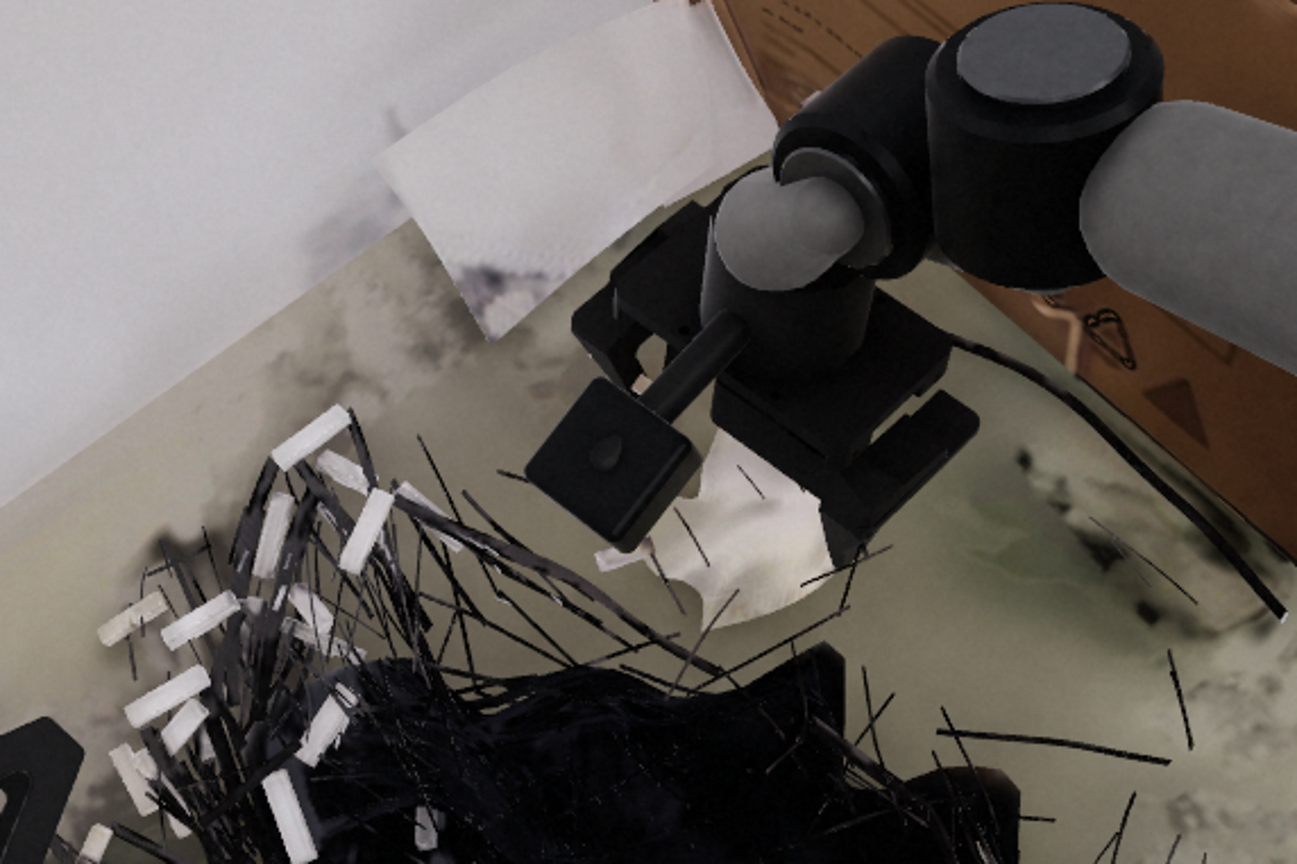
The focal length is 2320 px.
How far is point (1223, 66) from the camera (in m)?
0.704
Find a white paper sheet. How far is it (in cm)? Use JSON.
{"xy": [524, 216], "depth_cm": 93.1}
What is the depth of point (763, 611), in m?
0.864
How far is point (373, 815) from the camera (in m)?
0.765
